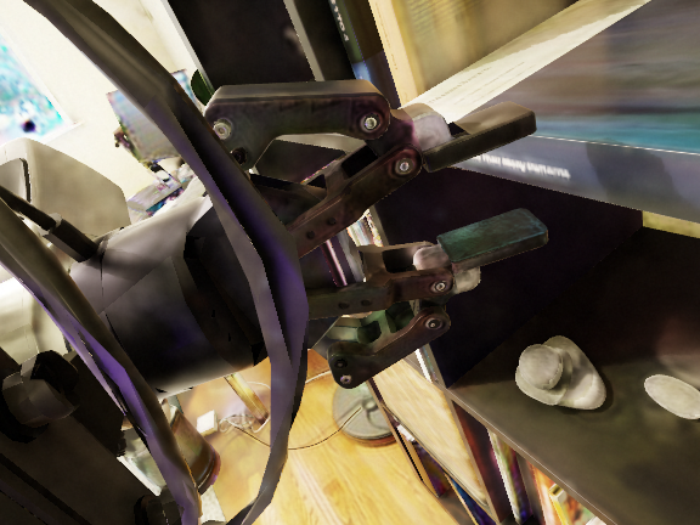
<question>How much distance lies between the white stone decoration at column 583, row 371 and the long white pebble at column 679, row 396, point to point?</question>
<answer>About 8.2 cm.</answer>
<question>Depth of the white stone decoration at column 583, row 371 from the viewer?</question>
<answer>About 50.3 cm.</answer>
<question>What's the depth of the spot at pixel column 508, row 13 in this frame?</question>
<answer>About 31.5 cm.</answer>
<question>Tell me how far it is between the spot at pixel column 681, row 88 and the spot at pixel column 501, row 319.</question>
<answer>About 42.6 cm.</answer>
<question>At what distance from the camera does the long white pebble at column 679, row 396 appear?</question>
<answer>About 44.5 cm.</answer>
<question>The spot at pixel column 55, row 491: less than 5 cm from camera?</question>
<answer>Nope.</answer>
